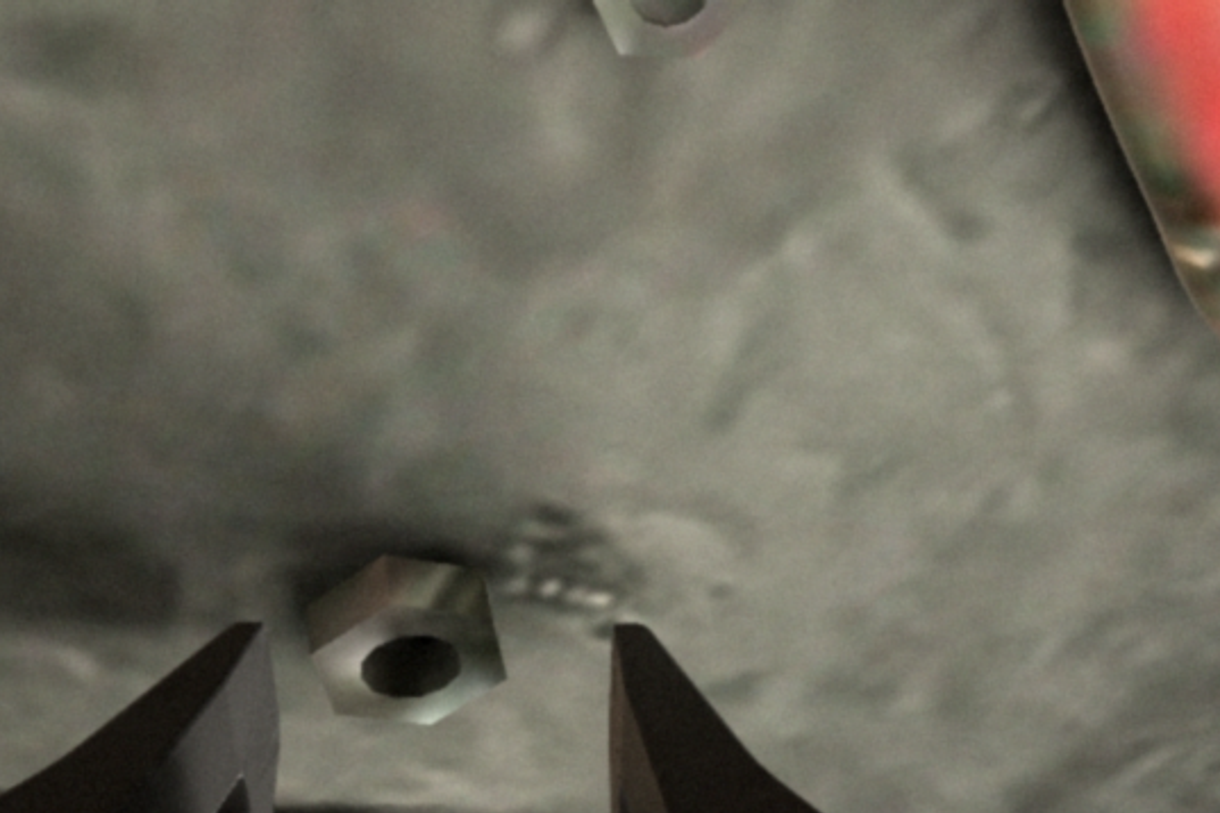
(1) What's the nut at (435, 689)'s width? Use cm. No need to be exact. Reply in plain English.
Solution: Best guess: 2 cm.
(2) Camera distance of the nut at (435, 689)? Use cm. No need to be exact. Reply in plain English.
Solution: Maybe 14 cm.
